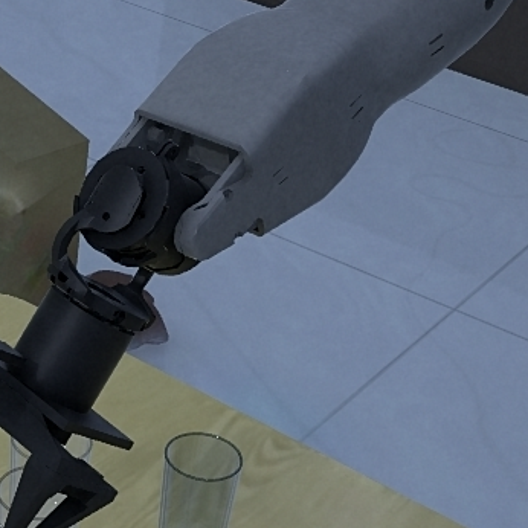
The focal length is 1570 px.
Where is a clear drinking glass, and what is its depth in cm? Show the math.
Position in the image: (211, 461)
Edges: (160, 495), (231, 510)
Span in pixels = sqrt((231 - 160)^2 + (510 - 495)^2) = 73 px
Physical span: about 4.7 cm
Distance = focal length * physical span / span in pixels = 1570 * 4.7 / 73 = 101.1 cm
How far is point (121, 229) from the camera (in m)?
0.88
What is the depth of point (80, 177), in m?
2.56
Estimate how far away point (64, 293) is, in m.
0.90
